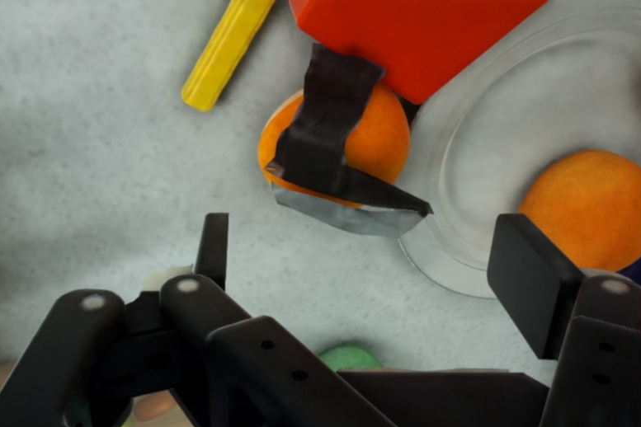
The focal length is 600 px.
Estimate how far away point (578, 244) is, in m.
0.258
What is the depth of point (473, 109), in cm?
25.5
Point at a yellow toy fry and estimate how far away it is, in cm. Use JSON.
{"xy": [224, 47], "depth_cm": 21.5}
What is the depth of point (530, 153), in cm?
27.4
